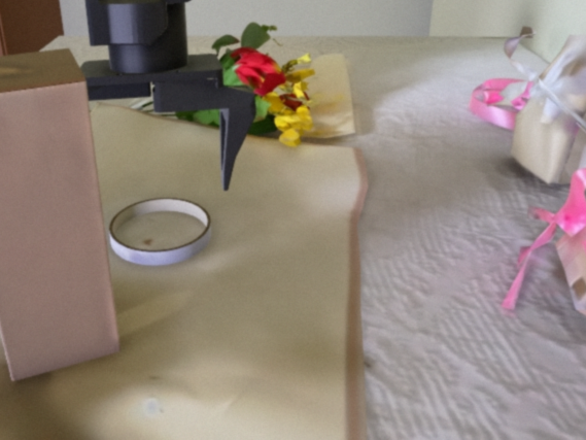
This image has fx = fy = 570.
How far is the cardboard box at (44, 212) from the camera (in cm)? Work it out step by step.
Physical size ≈ 17.9 cm
Edges: (7, 55), (80, 362)
Apparent size = √((80 − 7)² + (362 − 55)²) = 316 px
Distance from the camera = focal length × physical size ÷ apparent size = 570 × 17.9 ÷ 316 = 32.3 cm
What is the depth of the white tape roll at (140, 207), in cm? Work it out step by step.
Physical size ≈ 7.9 cm
Edges: (109, 231), (211, 231)
Apparent size = 211 − 109 = 102 px
Distance from the camera = focal length × physical size ÷ apparent size = 570 × 7.9 ÷ 102 = 44.1 cm
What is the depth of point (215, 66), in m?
0.399
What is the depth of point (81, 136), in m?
0.284
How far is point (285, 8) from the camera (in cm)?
198.8
